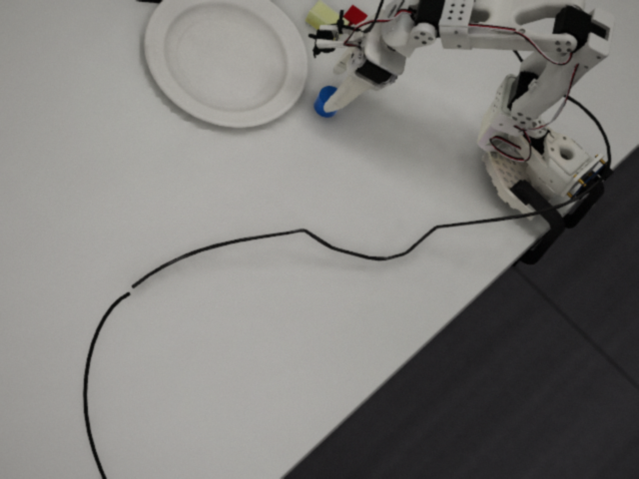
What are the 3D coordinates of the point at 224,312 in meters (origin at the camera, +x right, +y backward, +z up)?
(-0.092, -2.065, -0.071)

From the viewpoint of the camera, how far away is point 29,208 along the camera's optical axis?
2057mm

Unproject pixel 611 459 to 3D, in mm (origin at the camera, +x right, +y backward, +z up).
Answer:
(404, -2956, -305)

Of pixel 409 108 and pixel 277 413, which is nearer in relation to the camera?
pixel 277 413

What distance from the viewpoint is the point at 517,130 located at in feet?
7.02

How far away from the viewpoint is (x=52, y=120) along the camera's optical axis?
6.917 feet

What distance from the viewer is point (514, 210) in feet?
7.27

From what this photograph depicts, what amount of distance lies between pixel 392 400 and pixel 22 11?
957 millimetres

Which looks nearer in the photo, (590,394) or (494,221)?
(494,221)

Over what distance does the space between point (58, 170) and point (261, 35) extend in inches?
11.02

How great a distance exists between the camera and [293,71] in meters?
2.21

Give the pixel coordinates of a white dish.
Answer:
(196, 54)

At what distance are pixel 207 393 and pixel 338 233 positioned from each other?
233 millimetres

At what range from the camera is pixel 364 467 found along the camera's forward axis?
2.84 meters

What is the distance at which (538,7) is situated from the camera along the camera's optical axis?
203.6cm

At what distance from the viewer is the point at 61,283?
2.03 metres

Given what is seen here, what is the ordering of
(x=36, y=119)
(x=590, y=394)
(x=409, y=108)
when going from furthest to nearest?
1. (x=590, y=394)
2. (x=409, y=108)
3. (x=36, y=119)

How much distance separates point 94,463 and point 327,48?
47.9cm
